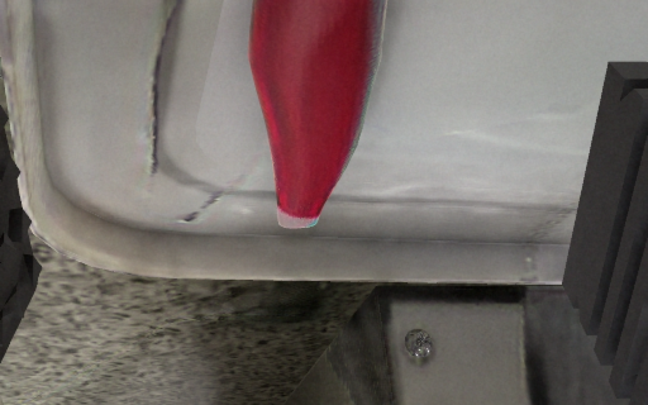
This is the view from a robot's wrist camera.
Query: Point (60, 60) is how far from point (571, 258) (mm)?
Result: 115 millimetres.
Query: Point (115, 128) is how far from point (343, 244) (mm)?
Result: 88 millimetres.
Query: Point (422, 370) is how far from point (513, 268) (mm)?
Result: 47 millimetres.
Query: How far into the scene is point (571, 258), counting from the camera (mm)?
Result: 76 millimetres.
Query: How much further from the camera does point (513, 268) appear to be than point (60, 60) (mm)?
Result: 99 millimetres.
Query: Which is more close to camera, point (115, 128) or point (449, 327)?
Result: Point (115, 128).
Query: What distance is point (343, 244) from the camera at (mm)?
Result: 239 millimetres.
